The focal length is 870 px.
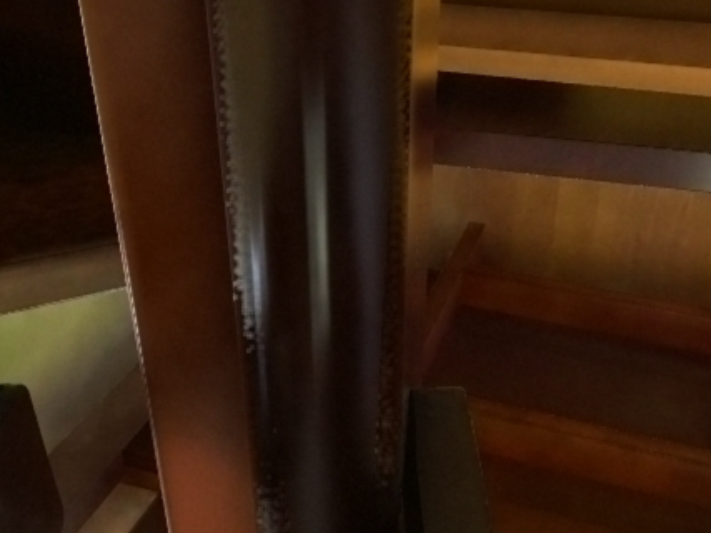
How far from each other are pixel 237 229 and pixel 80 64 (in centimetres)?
41.8

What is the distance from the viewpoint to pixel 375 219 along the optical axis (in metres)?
0.053

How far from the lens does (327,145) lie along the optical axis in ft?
0.163

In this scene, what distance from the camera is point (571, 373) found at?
1.130 m

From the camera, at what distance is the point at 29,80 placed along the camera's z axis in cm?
45.6

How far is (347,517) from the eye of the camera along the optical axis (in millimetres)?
63

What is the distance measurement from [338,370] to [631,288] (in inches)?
50.31

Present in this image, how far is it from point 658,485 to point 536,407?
0.692ft

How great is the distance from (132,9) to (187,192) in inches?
0.47

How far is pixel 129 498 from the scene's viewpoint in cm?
96.2

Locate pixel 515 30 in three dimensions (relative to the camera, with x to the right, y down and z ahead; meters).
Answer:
(0.077, -0.112, 0.427)

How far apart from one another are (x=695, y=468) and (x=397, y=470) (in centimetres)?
88.2

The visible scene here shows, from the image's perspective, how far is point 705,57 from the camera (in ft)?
1.264

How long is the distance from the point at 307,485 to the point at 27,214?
0.346 m

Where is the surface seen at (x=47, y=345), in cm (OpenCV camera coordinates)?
(-36.7, 9.6, 104.3)

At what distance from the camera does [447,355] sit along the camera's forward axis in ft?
3.801

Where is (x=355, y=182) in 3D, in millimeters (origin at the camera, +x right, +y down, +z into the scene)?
(0, -5, 51)

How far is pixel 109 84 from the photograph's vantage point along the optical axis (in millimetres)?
57
